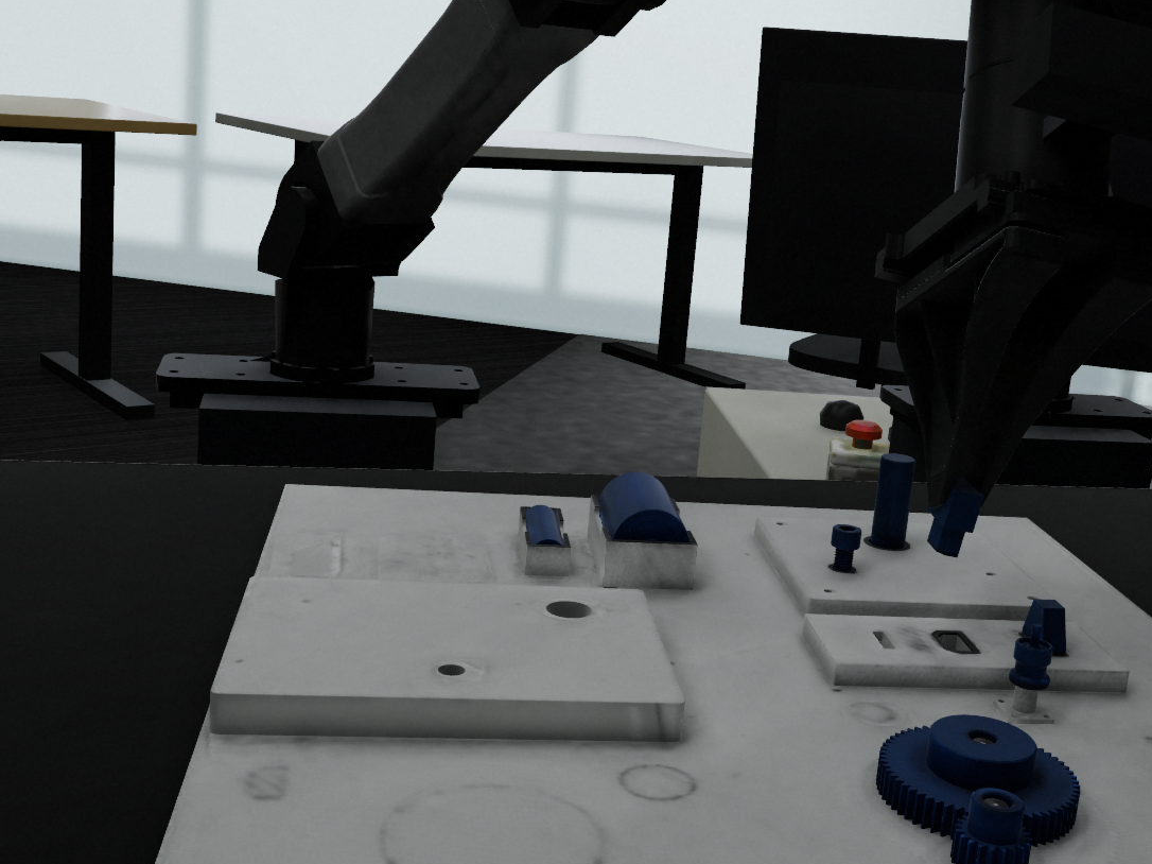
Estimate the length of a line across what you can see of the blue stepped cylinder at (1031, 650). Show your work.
Actual size: about 2.4 cm
Edge pixels: (1028, 689), (1034, 623)
Size in pixels = sqrt((1034 - 1028)^2 + (689 - 623)^2) = 66 px
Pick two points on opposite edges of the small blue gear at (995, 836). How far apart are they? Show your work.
Actual size: about 2.2 cm
Edge pixels: (953, 829), (1031, 842)
Size in pixels = sqrt((1031 - 953)^2 + (842 - 829)^2) = 79 px
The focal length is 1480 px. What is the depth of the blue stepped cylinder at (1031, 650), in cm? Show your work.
Distance = focal length * actual size / size in pixels = 1480 * 2.4 / 66 = 53.8 cm
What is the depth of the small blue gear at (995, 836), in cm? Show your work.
Distance = focal length * actual size / size in pixels = 1480 * 2.2 / 79 = 41.2 cm
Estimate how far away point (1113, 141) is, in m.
1.810
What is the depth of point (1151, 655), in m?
0.607
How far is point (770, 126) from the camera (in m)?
1.929
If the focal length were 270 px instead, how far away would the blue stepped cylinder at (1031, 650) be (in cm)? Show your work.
Distance = focal length * actual size / size in pixels = 270 * 2.4 / 66 = 9.8 cm
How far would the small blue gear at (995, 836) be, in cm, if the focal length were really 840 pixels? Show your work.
Distance = focal length * actual size / size in pixels = 840 * 2.2 / 79 = 23.4 cm
